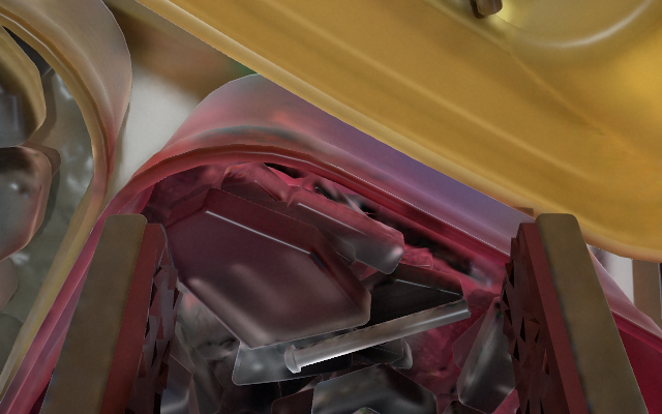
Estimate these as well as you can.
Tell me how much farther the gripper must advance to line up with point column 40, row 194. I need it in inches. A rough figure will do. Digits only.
2
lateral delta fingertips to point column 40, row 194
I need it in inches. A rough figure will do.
left by 3
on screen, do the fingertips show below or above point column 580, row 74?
Below.
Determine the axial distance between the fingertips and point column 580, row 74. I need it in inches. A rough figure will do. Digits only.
3
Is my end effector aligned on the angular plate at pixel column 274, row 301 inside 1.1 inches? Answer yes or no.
No.
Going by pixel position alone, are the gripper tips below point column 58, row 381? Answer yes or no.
No.
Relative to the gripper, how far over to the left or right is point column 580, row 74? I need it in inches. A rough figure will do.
right by 2
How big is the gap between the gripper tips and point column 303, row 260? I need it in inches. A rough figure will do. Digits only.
3
